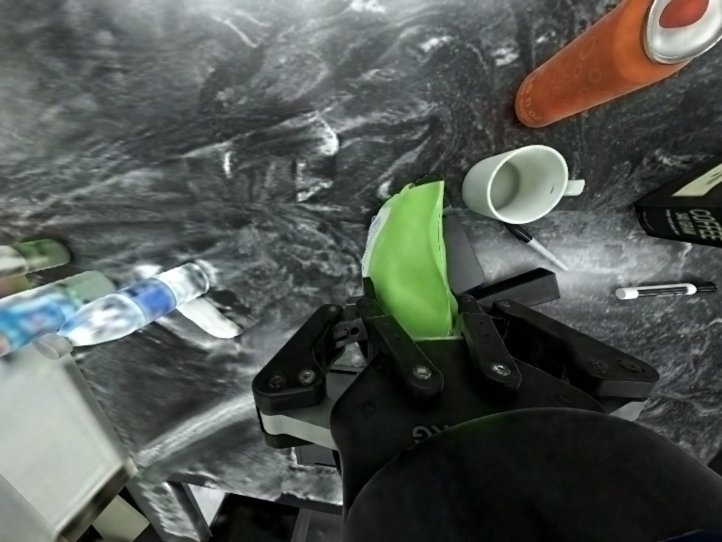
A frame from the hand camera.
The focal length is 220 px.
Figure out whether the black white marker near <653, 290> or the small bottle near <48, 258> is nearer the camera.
the black white marker
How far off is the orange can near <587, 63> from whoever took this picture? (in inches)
approx. 7.2 in
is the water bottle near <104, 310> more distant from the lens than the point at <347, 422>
yes
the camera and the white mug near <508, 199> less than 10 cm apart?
no
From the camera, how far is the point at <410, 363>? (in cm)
approx. 7.2 cm
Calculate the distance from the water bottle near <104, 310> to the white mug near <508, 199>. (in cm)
approx. 59.7 cm
